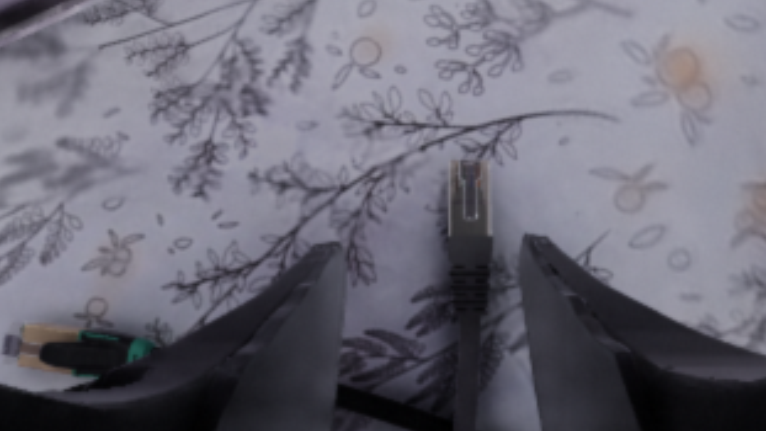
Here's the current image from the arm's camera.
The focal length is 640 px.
Operator: Which of the grey plug at pixel column 464, row 220 and the spot at column 237, row 240 is closer to the fingertips of the robot arm?
Robot: The grey plug at pixel column 464, row 220.
Operator: How much more must the gripper move forward for its fingers to be level with the spot at column 62, row 168?
Robot: 4.4 centimeters.
Operator: sideways move needed to align with the spot at column 62, row 168?
Robot: Left 10.8 centimeters.
